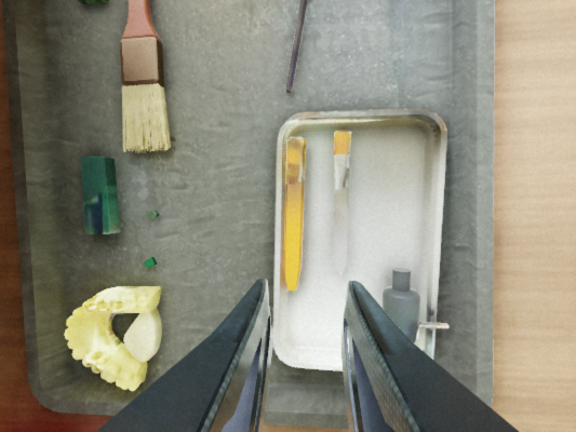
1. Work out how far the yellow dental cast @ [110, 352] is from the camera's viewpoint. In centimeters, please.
Approx. 18.8 centimeters
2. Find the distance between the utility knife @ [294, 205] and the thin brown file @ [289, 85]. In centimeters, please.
Approx. 7.3 centimeters
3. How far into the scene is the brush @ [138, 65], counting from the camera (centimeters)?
Approx. 17.7 centimeters
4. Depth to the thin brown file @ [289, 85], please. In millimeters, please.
Approx. 172 millimeters
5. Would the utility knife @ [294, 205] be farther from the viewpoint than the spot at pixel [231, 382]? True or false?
True
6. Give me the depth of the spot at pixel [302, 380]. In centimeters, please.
Approx. 18.4 centimeters
